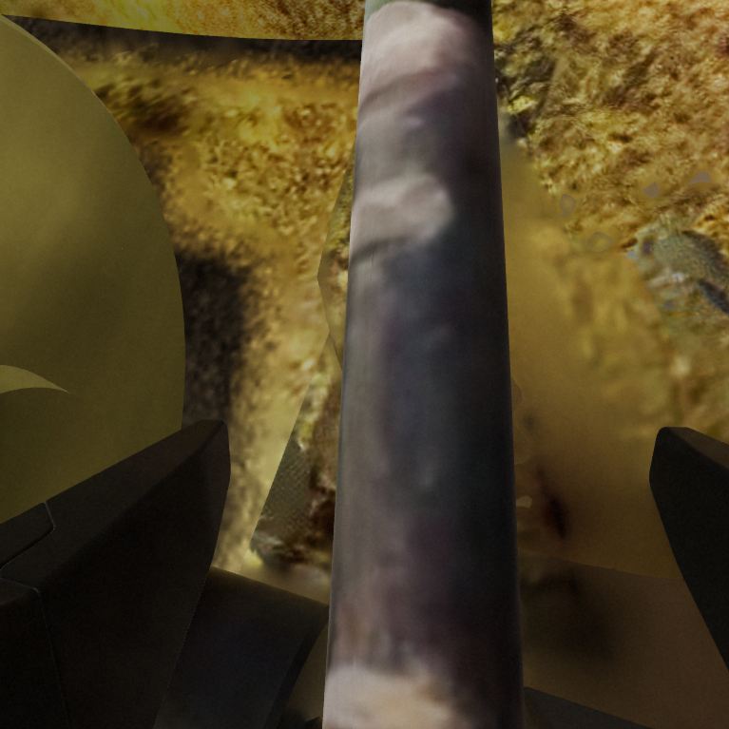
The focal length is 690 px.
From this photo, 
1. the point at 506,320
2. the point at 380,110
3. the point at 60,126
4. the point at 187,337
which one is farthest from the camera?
the point at 187,337

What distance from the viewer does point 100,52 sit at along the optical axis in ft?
2.488

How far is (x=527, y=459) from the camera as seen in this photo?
0.813 feet

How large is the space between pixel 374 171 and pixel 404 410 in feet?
0.202

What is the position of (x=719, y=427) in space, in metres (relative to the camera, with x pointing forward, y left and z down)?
(0.242, -0.125, 0.022)

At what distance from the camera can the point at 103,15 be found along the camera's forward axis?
15.39 inches

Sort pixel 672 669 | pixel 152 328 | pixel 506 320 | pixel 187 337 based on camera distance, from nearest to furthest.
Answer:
pixel 506 320
pixel 672 669
pixel 152 328
pixel 187 337

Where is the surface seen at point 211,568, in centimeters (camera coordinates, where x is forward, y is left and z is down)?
(17.0, 3.8, 5.0)

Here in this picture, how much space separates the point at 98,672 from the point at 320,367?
0.198 m

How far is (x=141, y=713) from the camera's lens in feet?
0.261

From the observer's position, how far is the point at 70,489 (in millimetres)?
79

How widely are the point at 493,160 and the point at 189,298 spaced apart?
49.1 centimetres

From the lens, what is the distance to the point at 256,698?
13.1 cm

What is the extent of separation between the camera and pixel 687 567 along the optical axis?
3.80 inches

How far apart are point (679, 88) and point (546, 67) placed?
54 millimetres

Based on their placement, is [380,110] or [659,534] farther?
[659,534]

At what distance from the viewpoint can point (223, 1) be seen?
0.357 metres

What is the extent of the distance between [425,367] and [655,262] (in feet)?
0.551

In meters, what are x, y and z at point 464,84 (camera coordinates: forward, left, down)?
(0.165, -0.024, -0.067)

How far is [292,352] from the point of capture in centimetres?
56.1

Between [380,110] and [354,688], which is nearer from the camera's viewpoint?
[354,688]

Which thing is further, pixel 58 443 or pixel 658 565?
pixel 658 565

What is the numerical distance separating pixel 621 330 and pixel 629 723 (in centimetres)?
13.0
